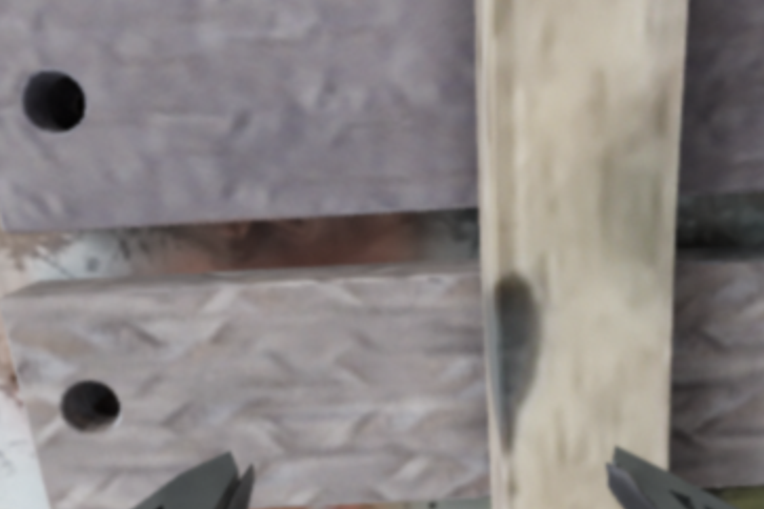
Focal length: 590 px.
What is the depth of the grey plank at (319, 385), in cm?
17.1
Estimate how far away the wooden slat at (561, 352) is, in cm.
14.5
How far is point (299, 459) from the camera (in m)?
0.17
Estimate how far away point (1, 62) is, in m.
0.16
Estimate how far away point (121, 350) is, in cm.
16.9
